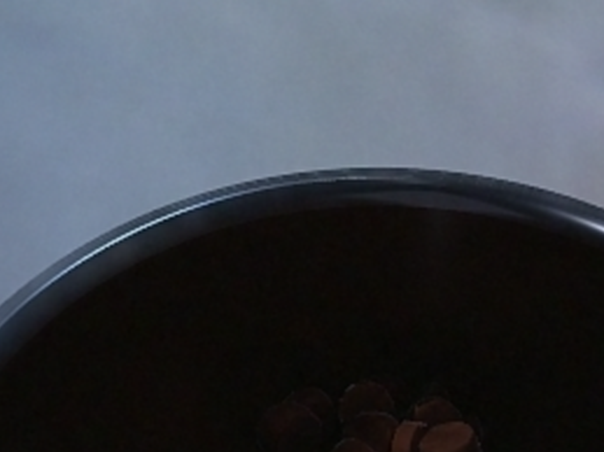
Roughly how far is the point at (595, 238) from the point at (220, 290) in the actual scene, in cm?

4.3 centimetres

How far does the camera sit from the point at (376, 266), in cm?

13.4 centimetres

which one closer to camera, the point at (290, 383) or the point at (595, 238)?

the point at (595, 238)

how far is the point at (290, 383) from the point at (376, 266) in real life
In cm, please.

2.1 centimetres

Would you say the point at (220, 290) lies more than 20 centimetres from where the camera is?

no

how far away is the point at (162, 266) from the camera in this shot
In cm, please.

12.4 centimetres

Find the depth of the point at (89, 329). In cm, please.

12.1 centimetres

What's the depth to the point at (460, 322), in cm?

13.7 centimetres

